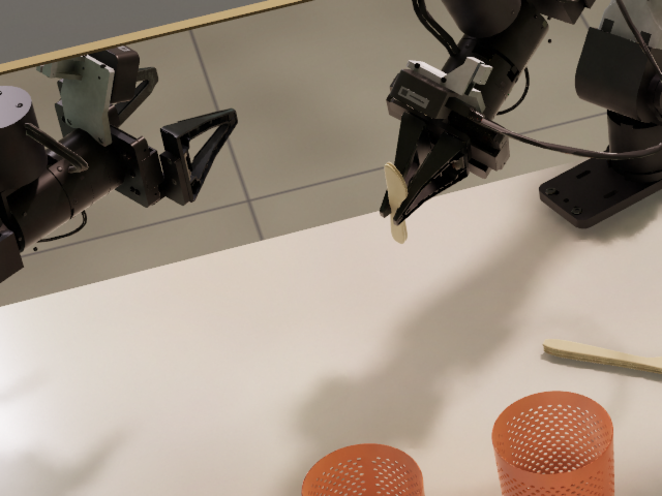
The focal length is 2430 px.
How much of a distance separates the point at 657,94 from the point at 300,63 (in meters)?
1.794

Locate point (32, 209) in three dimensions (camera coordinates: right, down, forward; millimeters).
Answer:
(-232, -30, 1892)

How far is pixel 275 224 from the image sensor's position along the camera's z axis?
3.561 meters

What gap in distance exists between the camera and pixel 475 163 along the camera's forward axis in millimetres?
1962

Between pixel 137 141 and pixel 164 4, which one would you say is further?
pixel 137 141

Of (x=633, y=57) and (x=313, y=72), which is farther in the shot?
(x=313, y=72)

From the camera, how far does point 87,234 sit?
11.821 feet

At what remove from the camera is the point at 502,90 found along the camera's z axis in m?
1.952

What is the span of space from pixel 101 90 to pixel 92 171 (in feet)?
0.224

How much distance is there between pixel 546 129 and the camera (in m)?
3.654

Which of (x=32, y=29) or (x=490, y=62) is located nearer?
(x=32, y=29)

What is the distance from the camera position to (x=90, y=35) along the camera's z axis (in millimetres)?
1374

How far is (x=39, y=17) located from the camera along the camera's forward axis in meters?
1.360

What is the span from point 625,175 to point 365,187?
1.412 meters

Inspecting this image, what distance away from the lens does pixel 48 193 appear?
6.232 feet

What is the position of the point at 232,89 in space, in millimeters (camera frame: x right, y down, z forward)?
(-156, -251, 3844)

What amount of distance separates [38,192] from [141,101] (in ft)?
0.562
